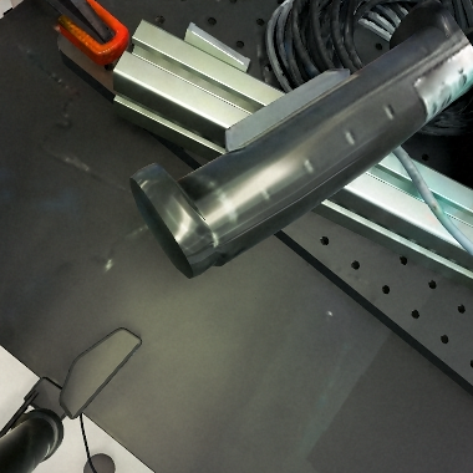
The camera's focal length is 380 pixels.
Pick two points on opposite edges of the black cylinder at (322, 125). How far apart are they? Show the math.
Real size ~ 5.3 cm
Edge pixels: (299, 85), (354, 179)
Apparent size = sqrt((354 - 299)**2 + (179 - 85)**2) = 109 px
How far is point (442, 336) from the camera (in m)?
0.254
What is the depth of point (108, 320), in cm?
23.1
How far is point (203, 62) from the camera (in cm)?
21.2
